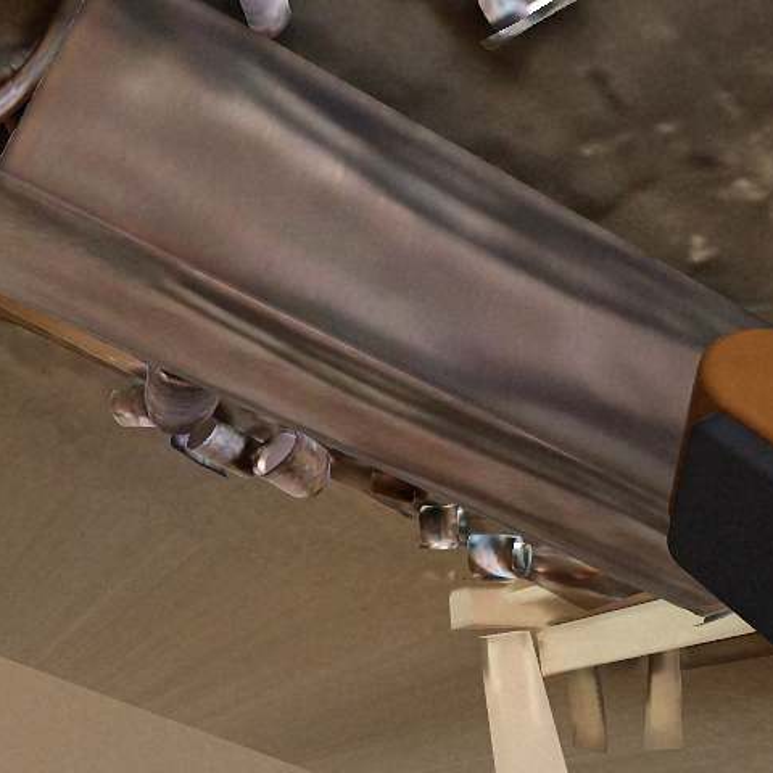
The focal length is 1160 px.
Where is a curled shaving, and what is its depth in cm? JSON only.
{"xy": [284, 467], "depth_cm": 37.3}
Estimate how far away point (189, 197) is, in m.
0.22
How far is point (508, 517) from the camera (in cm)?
29.2
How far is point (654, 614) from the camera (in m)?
1.74
